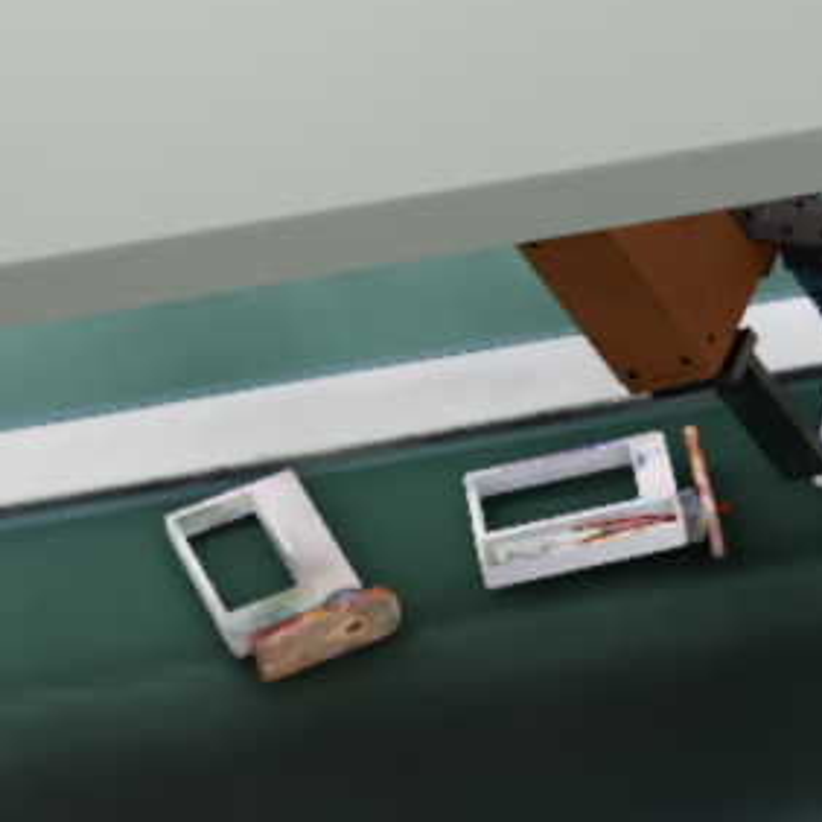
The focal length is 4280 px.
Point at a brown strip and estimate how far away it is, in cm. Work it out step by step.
Location: (380, 616)
Endpoints: (256, 659), (399, 604)
Apparent size = sqrt((399 - 256)^2 + (659 - 604)^2) = 153 px
Physical size ≈ 6.3 cm
Distance from the camera = focal length * physical size / apparent size = 4280 * 6.3 / 153 = 176.2 cm
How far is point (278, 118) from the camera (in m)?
1.26
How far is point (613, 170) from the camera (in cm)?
123.3
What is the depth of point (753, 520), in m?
1.80
